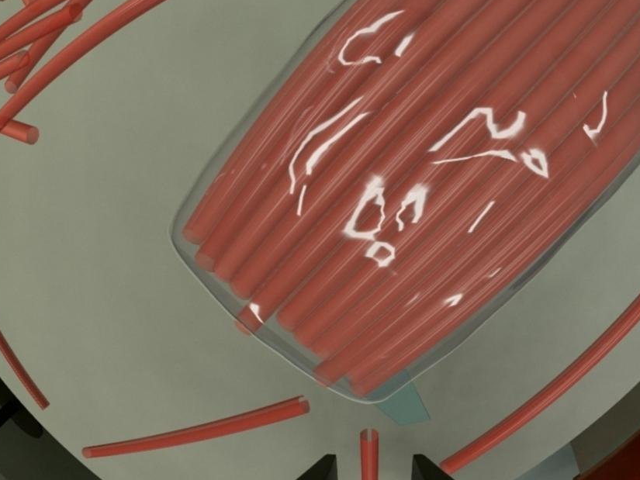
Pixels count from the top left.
Prompt: How far forward until the jaws are level with the spot at column 571, row 395?
Response: The forward offset of the spot at column 571, row 395 from the gripper's fingertips along the gripper's axis is 0.5 centimetres.

Prompt: how much left or right till im lined up with the spot at column 78, row 426
Response: The arm's lateral step to align the jaws with the spot at column 78, row 426 is 12.8 centimetres left.

Prompt: how far is the spot at column 261, row 471 away from the gripper tips
Response: From the end effector fingertips to the spot at column 261, row 471 it is 4.4 centimetres.

